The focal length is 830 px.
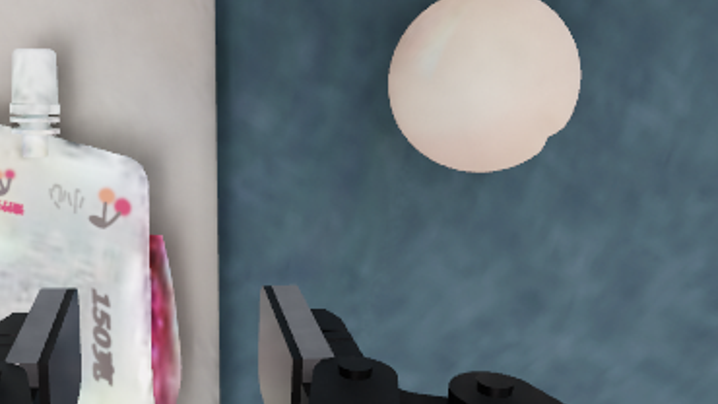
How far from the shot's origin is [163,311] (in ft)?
0.99

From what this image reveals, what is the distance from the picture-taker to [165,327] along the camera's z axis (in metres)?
0.30

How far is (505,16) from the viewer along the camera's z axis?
27.8cm

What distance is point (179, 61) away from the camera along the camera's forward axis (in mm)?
298

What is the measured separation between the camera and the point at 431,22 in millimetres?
285

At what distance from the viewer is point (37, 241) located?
275mm

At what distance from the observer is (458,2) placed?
11.23 inches

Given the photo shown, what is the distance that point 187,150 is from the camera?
307 mm

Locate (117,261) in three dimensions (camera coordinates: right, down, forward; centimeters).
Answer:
(-8.6, 2.1, 28.3)

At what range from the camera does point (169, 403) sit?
1.027 feet
